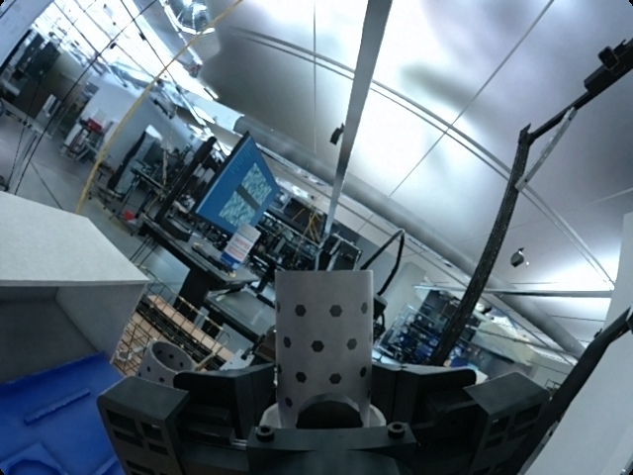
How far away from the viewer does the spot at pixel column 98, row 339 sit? 11.1 inches.
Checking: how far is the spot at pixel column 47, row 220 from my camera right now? 8.0 inches.
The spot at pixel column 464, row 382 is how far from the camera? 3.6 inches.
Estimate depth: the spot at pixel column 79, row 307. 11.3 inches.
